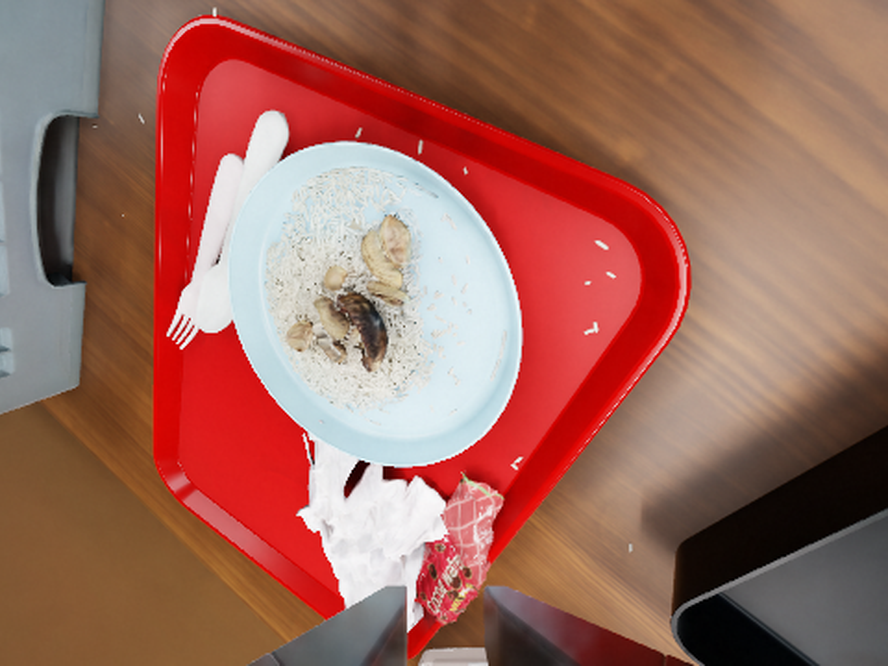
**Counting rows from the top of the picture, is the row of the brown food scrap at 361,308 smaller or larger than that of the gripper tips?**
Smaller

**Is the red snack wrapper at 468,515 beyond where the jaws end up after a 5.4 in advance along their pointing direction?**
Yes

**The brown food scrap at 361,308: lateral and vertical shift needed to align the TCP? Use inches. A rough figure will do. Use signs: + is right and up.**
[-1, 3]

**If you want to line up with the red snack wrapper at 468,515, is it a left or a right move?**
right

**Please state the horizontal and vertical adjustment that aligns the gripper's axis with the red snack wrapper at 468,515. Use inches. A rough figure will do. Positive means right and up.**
[1, -2]

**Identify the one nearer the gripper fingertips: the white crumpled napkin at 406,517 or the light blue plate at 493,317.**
light blue plate

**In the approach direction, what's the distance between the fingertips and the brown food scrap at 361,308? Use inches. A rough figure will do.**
5

